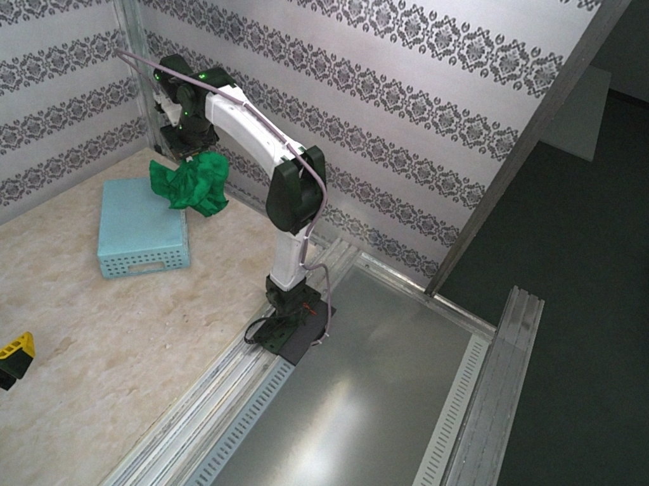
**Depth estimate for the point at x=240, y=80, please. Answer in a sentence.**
The image puts the point at x=240, y=80 at a depth of 0.974 metres.

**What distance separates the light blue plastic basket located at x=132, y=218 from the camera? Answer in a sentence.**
The distance from the camera to the light blue plastic basket located at x=132, y=218 comes out to 0.970 metres.

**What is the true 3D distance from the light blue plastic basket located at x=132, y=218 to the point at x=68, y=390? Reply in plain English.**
Straight-line distance, the light blue plastic basket located at x=132, y=218 to the point at x=68, y=390: 0.417 metres.

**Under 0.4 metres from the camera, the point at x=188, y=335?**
Nope

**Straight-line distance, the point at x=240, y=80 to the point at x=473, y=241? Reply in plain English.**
Straight-line distance, the point at x=240, y=80 to the point at x=473, y=241: 1.810 metres.

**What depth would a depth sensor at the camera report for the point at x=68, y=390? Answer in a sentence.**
The point at x=68, y=390 has a depth from the camera of 0.768 metres.

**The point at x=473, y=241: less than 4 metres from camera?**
Yep

